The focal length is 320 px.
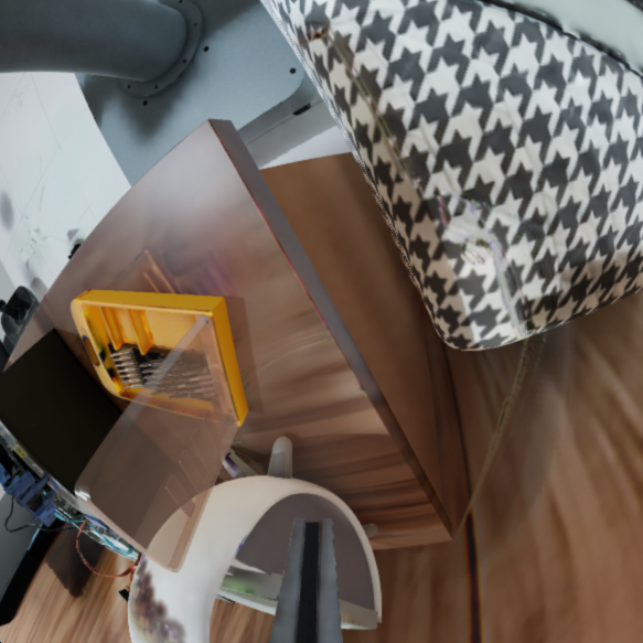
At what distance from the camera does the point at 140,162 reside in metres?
0.595

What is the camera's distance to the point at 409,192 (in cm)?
24.8

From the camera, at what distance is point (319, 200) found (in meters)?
0.292

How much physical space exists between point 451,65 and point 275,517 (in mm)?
346

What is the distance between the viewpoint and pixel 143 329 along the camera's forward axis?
0.641 feet

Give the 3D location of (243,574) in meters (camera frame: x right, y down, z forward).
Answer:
(-0.050, 0.157, 0.150)

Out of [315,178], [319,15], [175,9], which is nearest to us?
[319,15]

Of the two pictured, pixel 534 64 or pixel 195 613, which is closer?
pixel 195 613

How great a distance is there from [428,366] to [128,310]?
21.73 inches

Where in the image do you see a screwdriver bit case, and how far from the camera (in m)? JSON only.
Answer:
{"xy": [149, 454], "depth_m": 0.106}

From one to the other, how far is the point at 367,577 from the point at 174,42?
0.879 meters

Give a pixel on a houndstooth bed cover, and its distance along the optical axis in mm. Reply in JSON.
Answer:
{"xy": [502, 189], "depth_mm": 211}

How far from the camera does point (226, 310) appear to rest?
17.6 cm

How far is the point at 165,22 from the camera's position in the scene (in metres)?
0.354

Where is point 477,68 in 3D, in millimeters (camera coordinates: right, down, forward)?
(117, -193, 167)

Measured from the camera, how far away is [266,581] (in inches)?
5.71

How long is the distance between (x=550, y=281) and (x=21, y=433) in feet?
1.590

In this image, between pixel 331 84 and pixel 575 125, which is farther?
pixel 331 84

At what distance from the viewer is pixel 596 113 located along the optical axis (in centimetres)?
15.1
